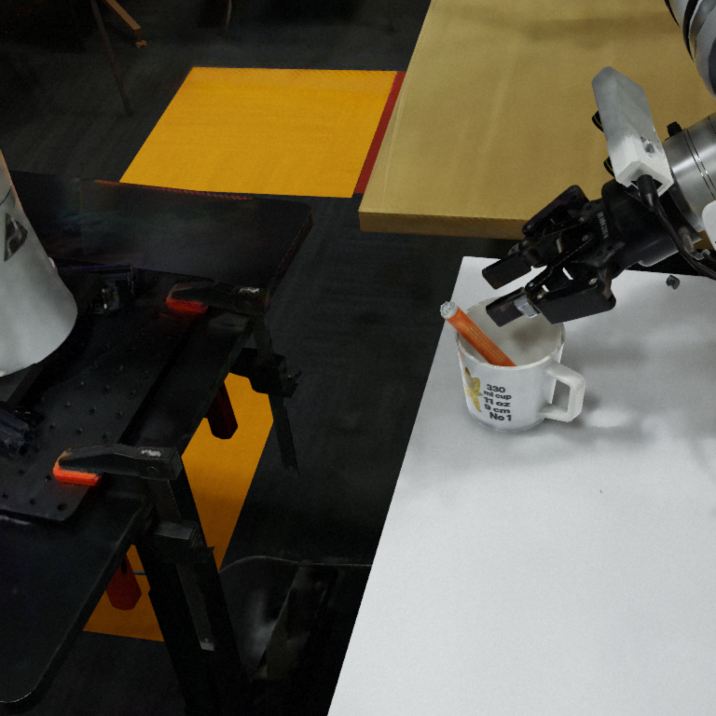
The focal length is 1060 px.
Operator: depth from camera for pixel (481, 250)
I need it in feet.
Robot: Approximately 7.6 ft
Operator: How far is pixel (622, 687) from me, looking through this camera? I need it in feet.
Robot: Approximately 2.5 ft
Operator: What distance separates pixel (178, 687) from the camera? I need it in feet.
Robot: Approximately 5.3 ft
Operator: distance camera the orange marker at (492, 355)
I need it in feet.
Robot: Approximately 3.1 ft
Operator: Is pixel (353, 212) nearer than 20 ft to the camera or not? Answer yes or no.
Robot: Yes
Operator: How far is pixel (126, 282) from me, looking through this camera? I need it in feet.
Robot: Approximately 3.3 ft
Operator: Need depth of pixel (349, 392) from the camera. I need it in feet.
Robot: Approximately 6.7 ft
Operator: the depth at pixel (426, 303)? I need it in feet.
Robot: Approximately 7.3 ft
